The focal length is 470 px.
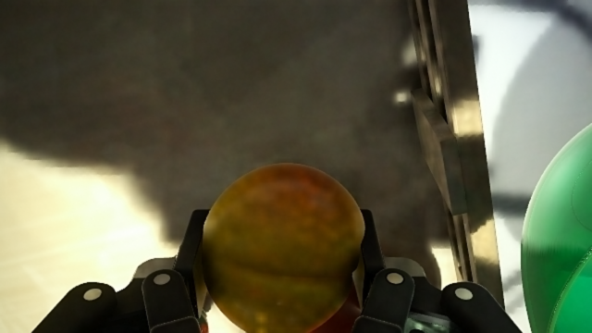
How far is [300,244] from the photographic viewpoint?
144 millimetres

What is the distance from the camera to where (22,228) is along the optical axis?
232mm

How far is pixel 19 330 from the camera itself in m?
0.266

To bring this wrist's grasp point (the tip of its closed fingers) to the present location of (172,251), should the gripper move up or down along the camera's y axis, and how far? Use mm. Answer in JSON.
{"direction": "down", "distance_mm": 20}

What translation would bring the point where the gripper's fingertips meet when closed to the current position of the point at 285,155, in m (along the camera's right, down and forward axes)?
(0.000, -0.028, 0.023)

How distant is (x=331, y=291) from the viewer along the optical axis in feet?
0.497

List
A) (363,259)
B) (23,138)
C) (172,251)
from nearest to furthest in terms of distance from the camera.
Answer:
(363,259) < (23,138) < (172,251)

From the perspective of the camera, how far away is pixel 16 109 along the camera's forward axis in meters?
0.202

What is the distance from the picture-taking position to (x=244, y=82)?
194mm

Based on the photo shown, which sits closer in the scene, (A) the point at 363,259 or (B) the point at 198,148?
(A) the point at 363,259

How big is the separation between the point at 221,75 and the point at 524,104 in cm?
12.9

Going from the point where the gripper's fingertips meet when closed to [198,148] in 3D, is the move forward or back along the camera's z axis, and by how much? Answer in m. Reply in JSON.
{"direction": "forward", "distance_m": 0.023}

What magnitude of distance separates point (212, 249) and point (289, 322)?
0.034m

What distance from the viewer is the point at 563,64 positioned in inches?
7.55

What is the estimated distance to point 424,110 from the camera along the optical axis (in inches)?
6.86

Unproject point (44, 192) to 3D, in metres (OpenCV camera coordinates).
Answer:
(-0.119, 0.012, 0.222)

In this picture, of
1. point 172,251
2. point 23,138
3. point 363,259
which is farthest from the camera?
point 172,251

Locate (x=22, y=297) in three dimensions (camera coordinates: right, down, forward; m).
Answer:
(-0.148, 0.071, 0.254)

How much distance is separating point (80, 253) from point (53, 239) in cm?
1.5

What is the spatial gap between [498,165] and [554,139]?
0.026 meters

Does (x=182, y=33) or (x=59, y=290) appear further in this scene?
(x=59, y=290)

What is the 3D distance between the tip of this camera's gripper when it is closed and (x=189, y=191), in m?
0.057

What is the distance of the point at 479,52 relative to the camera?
0.190m

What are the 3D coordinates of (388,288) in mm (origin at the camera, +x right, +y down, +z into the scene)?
(27, 35, 134)

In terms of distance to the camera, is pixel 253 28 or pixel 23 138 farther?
pixel 23 138

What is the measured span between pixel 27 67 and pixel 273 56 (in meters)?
0.102

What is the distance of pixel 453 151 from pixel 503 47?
6.5 cm
